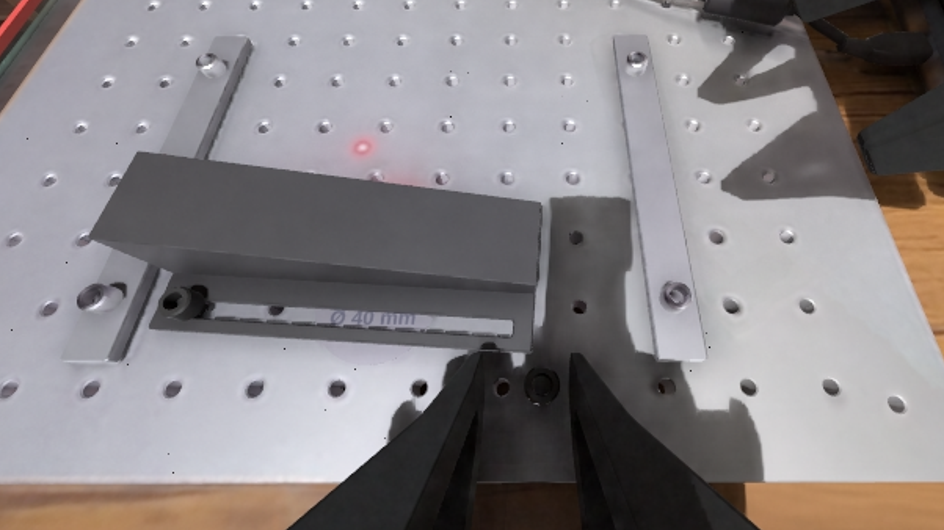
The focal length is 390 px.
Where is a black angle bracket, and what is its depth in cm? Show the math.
Location: (336, 228)
Edge pixels: (89, 233), (536, 289)
Span in the image = √((536 - 89)² + (289 - 233)²) = 450 px
Actual span ≈ 12.4 cm
Depth = focal length × actual span / span in the image = 390 × 12.4 / 450 = 10.7 cm
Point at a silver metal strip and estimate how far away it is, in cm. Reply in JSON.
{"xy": [670, 265], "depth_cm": 12.9}
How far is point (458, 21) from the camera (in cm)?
18.5
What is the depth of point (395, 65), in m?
0.17
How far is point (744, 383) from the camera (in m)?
0.12
